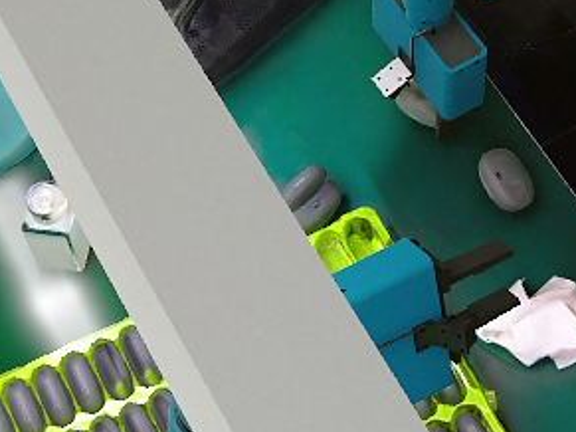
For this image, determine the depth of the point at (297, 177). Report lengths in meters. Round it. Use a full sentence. In camera coordinates, the point at (297, 177) has a depth of 1.7 m.
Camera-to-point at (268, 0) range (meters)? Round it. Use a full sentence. The camera is separated from the point at (268, 0) by 1.8 m.
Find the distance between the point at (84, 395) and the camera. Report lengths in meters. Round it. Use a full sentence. The range from the camera to the point at (84, 395) is 1.6 m.
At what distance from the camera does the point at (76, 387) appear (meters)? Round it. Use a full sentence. Along the camera's viewing axis, the point at (76, 387) is 1.6 m out.
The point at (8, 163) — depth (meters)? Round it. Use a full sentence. The estimated depth of the point at (8, 163) from the camera is 1.8 m.
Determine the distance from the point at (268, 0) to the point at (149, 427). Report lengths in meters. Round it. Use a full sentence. The 3D distance between the point at (268, 0) and the point at (149, 427) comes to 0.5 m.
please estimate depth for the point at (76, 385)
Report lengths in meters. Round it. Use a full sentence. From the lens, the point at (76, 385) is about 1.6 m away.
